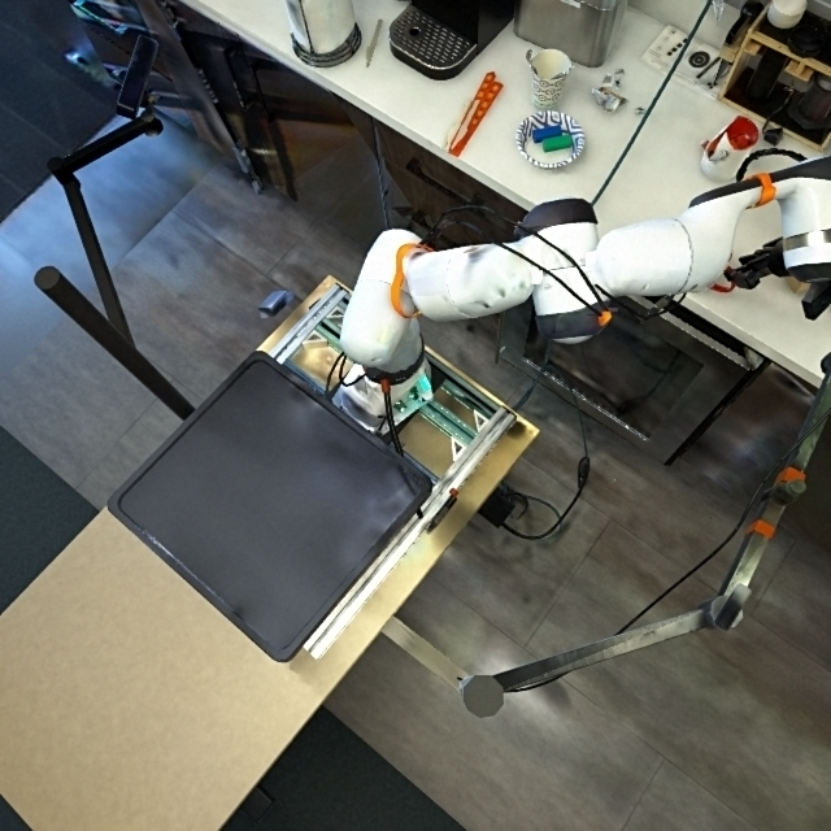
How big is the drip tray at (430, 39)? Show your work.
Physical span ≈ 20.7 cm
Edges: (390, 23), (464, 67)
Apparent span = √((464 − 390)² + (67 − 23)²) = 86 px
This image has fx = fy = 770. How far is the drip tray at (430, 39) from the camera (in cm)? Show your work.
Depth = focal length × physical span / apparent span = 770 × 20.7 / 86 = 185.3 cm
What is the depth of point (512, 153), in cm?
174.5
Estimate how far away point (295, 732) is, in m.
1.46
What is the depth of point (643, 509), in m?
2.33
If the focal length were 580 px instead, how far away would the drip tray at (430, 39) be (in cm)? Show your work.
Depth = focal length × physical span / apparent span = 580 × 20.7 / 86 = 139.6 cm
